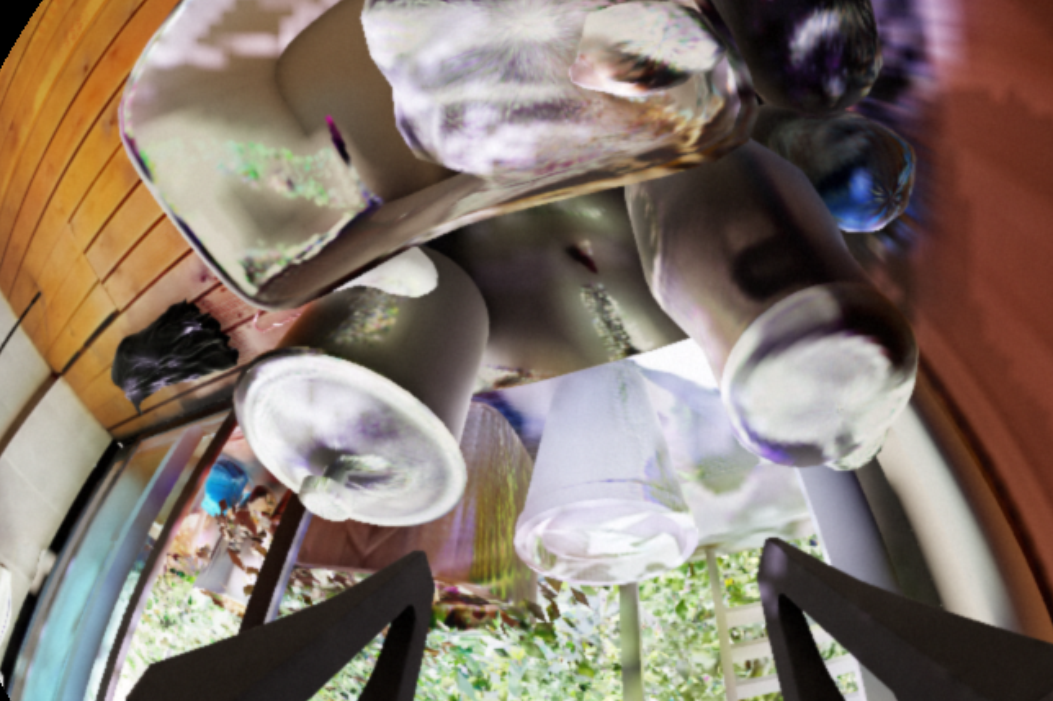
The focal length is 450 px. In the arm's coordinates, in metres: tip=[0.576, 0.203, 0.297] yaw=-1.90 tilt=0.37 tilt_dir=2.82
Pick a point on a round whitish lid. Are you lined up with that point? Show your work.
Round whitish lid: pixel (849, 373)
Where the gripper would land: (586, 183)
Offset right in the picture ≈ 0.089 m
Offset up in the picture ≈ 0.015 m (measured parallel to the ground, though from here the point appears below the landing spot)
Picture right, in the arm's axes = (cos(yaw), sin(yaw)) = (cos(-1.90), sin(-1.90)) = (-0.323, -0.946)
Picture up, in the arm's axes = (-sin(yaw), cos(yaw)) = (0.946, -0.323)
Move = offset right · picture right + offset up · picture up = 0.089 · (-0.323, -0.946) + 0.015 · (0.946, -0.323) = (-0.015, -0.089) m
Goal = tip + move = (0.576, 0.203) + (-0.015, -0.089) = (0.561, 0.114) m
Distance to move = √((-0.015)² + (-0.089)²) = 0.090 m
Lined up (within 0.02 m)? 0.090 ≥ 0.02, so no
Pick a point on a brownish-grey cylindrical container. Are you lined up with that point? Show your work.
Brownish-grey cylindrical container: pixel (703, 260)
Where the gripper would land: (586, 183)
Offset right in the picture ≈ 0.052 m
Offset up in the picture ≈ 0.019 m (measured parallel to the ground, though from here the point appears below the landing spot)
Picture right, in the arm's axes = (cos(yaw), sin(yaw)) = (cos(-1.90), sin(-1.90)) = (-0.323, -0.946)
Picture up, in the arm's axes = (-sin(yaw), cos(yaw)) = (0.946, -0.323)
Move = offset right · picture right + offset up · picture up = 0.052 · (-0.323, -0.946) + 0.019 · (0.946, -0.323) = (0.001, -0.055) m
Goal = tip + move = (0.576, 0.203) + (0.001, -0.055) = (0.577, 0.148) m
Distance to move = √(0.001² + (-0.055)²) = 0.055 m
Lined up (within 0.02 m)? 0.055 ≥ 0.02, so no
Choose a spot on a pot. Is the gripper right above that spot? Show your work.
Pot: pixel (373, 334)
Where the gripper would land: (586, 183)
Offset right in the picture ≈ -0.140 m
Offset up in the picture ≈ -0.046 m
Picture right, in the arm's axes = (cos(yaw), sin(yaw)) = (cos(-1.90), sin(-1.90)) = (-0.323, -0.946)
Picture up, in the arm's axes = (-sin(yaw), cos(yaw)) = (0.946, -0.323)
Move = offset right · picture right + offset up · picture up = -0.140 · (-0.323, -0.946) + (-0.046) · (0.946, -0.323) = (0.002, 0.147) m
Goal = tip + move = (0.576, 0.203) + (0.002, 0.147) = (0.578, 0.350) m
Distance to move = √(0.002² + 0.147²) = 0.147 m
Lined up (within 0.02 m)? 0.147 ≥ 0.02, so no
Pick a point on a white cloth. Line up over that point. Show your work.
White cloth: pixel (558, 54)
Where the gripper would land: (586, 183)
Offset right in the picture ≈ -0.009 m
Offset up in the picture ≈ 0.107 m
Picture right, in the arm's axes = (cos(yaw), sin(yaw)) = (cos(-1.90), sin(-1.90)) = (-0.323, -0.946)
Picture up, in the arm's axes = (-sin(yaw), cos(yaw)) = (0.946, -0.323)
Move = offset right · picture right + offset up · picture up = -0.009 · (-0.323, -0.946) + 0.107 · (0.946, -0.323) = (0.104, -0.026) m
Goal = tip + move = (0.576, 0.203) + (0.104, -0.026) = (0.680, 0.177) m
Distance to move = √(0.104² + (-0.026)²) = 0.107 m
Already lined up (within 0.02 m)? 0.107 ≥ 0.02, so no
